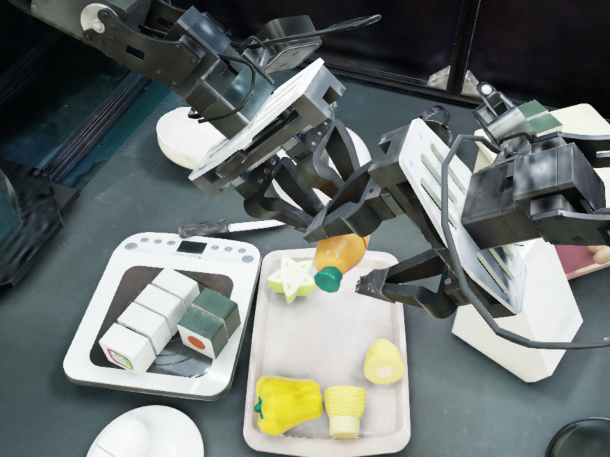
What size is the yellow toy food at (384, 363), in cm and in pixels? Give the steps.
True size ≈ 4.1 cm
Edges: (384, 339), (384, 383)
Size in the image = 383 − 339 = 44 px
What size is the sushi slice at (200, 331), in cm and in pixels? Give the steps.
True size ≈ 4.8 cm
Edges: (180, 321), (225, 344)
Size in the image = √((225 − 180)² + (344 − 321)²) = 51 px
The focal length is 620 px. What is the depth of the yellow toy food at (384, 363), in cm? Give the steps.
Distance from the camera = focal length × true size / size in the image = 620 × 4.1 / 44 = 57.8 cm
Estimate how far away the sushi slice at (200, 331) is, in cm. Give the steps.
Distance from the camera = focal length × true size / size in the image = 620 × 4.8 / 51 = 58.4 cm
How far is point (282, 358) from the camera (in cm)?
60.4
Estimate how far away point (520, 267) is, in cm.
43.3
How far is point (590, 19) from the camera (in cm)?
75.0
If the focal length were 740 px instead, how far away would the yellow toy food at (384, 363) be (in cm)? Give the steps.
Distance from the camera = focal length × true size / size in the image = 740 × 4.1 / 44 = 69.0 cm
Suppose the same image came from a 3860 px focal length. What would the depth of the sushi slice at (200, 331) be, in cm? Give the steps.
Distance from the camera = focal length × true size / size in the image = 3860 × 4.8 / 51 = 363.3 cm
